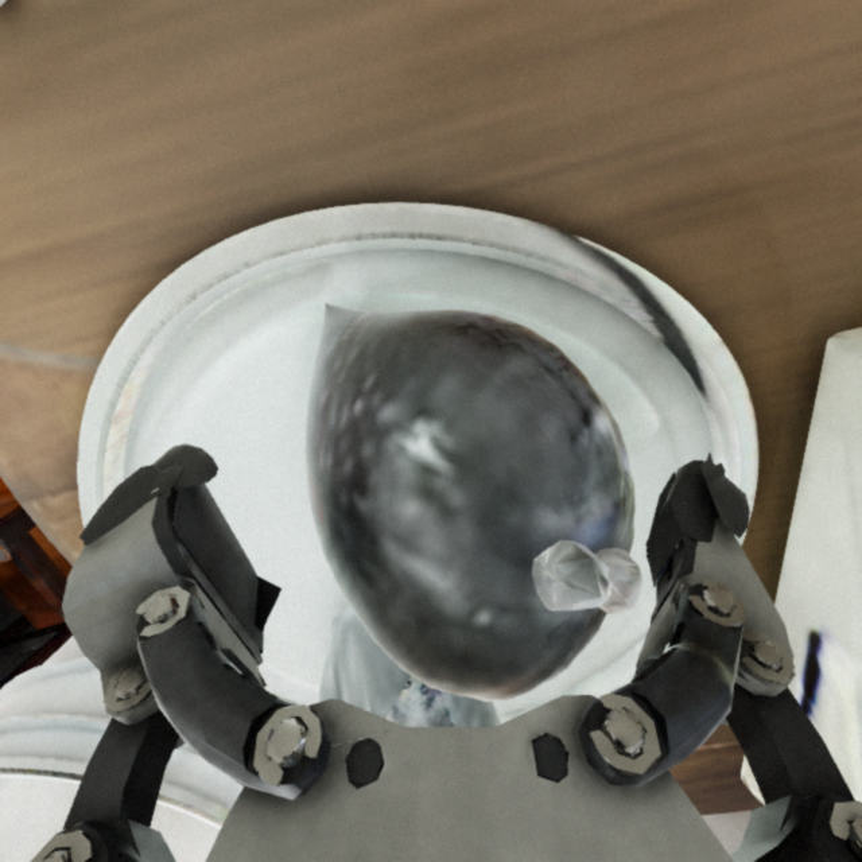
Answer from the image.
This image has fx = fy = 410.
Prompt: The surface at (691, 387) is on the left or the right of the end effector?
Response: right

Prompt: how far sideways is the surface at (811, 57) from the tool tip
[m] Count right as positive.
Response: +0.121

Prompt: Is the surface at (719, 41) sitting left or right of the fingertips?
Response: right

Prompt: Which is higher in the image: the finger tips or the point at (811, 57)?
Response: The point at (811, 57).

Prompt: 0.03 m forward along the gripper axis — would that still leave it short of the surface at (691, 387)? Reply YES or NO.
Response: YES.

